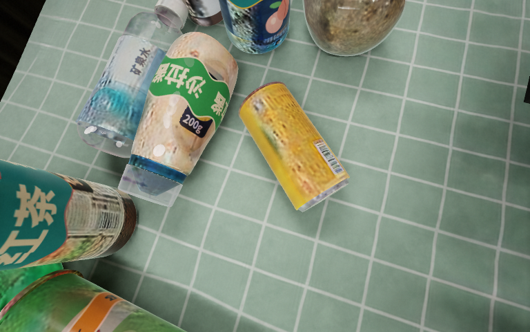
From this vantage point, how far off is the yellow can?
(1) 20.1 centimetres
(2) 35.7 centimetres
1
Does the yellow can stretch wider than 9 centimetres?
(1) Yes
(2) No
2
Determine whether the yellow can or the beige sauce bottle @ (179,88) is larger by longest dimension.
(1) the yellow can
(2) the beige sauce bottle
2
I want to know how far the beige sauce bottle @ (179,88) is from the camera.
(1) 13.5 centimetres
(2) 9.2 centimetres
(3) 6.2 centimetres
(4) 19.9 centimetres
4
